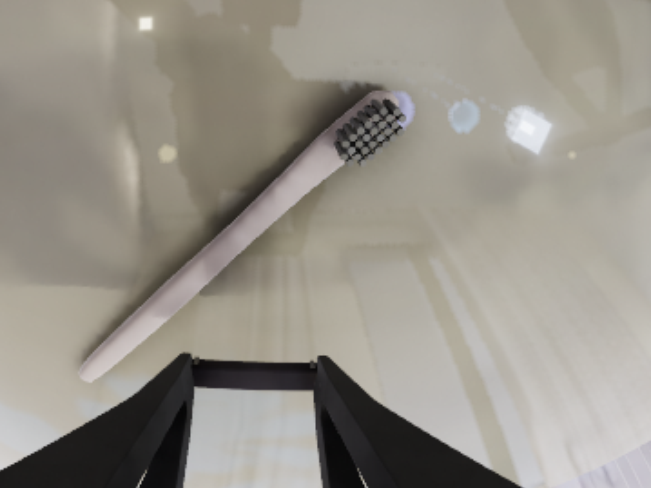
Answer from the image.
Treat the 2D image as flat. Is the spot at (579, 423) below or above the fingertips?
below
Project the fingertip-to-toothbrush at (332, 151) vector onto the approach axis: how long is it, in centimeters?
1.5 cm
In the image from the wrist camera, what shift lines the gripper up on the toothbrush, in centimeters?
right by 2.2 cm, up by 6.3 cm
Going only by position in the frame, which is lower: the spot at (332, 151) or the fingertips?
the fingertips
